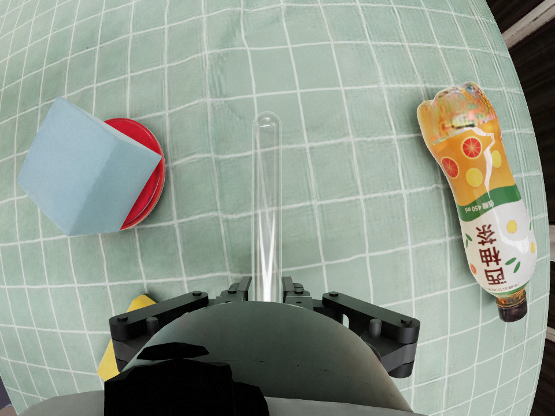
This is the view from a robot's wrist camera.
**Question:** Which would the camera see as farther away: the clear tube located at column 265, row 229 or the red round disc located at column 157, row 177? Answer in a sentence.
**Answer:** Of the clear tube located at column 265, row 229 and the red round disc located at column 157, row 177, the one with the larger depth is the red round disc.

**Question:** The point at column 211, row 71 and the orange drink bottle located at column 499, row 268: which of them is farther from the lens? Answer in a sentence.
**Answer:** Out of the point at column 211, row 71 and the orange drink bottle located at column 499, row 268, the one further from the camera is the point at column 211, row 71.

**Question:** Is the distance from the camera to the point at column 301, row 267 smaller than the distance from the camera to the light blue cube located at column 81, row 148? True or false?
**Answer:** false

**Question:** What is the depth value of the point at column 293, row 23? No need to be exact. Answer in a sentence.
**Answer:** The camera sees the point at column 293, row 23 at a depth of 0.24 meters.

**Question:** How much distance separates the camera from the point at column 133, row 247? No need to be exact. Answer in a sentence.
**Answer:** The distance between the camera and the point at column 133, row 247 comes out to 0.23 meters.

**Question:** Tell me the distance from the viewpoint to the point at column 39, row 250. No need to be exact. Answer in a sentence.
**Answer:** In this image, the depth of the point at column 39, row 250 is roughly 0.23 meters.

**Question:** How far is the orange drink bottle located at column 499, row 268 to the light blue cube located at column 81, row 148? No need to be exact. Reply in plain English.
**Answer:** Straight-line distance, the orange drink bottle located at column 499, row 268 to the light blue cube located at column 81, row 148: 0.30 meters.

